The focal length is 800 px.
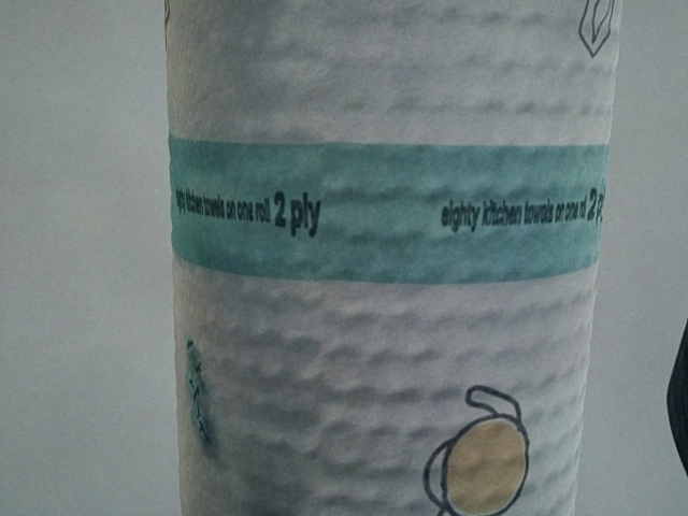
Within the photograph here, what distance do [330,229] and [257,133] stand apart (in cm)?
1.8

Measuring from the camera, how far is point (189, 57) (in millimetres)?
126

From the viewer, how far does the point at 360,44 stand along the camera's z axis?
4.32 inches

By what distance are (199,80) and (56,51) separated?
355 millimetres

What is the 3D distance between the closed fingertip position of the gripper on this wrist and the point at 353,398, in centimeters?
1.0

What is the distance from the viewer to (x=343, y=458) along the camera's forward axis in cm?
12.3

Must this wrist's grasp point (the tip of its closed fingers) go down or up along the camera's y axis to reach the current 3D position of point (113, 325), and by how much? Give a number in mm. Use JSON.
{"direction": "down", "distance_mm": 24}

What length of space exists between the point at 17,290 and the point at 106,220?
0.209 feet

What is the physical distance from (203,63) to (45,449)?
1.246 ft

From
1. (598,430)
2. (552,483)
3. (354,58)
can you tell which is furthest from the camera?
(598,430)

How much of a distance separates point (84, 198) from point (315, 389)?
0.352 metres

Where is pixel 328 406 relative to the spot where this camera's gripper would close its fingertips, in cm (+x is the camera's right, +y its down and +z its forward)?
(0.0, 0.9, 0.6)

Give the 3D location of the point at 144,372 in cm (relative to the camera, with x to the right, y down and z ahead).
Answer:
(-11.0, 6.3, 44.2)

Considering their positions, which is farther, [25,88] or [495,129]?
[25,88]

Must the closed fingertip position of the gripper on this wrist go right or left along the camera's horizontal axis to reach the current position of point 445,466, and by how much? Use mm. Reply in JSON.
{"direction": "right", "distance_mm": 18}

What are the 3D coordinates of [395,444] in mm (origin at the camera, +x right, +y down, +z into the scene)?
(8, 28, 122)

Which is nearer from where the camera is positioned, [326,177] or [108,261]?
[326,177]

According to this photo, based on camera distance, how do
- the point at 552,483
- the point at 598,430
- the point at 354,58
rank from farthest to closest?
the point at 598,430, the point at 552,483, the point at 354,58

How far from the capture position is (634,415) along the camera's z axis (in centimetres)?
43.0

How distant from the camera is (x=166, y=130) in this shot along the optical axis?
1.439 feet

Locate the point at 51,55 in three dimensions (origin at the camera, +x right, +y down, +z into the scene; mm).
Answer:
(-161, -111, 441)

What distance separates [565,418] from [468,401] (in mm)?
23

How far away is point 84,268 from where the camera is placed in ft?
1.452

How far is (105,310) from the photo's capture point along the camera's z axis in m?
0.443

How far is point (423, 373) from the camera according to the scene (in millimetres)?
119

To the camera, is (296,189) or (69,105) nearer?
(296,189)

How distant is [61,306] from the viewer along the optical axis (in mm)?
444
